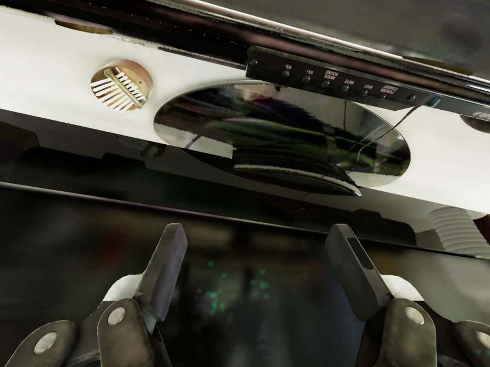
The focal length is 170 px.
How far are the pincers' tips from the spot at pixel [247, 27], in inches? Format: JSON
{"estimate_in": 4.0}

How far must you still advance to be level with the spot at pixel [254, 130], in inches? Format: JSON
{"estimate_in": 5.7}

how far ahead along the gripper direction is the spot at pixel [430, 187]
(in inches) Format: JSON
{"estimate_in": 7.2}

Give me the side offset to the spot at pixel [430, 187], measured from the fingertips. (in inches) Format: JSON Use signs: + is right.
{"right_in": 13.9}

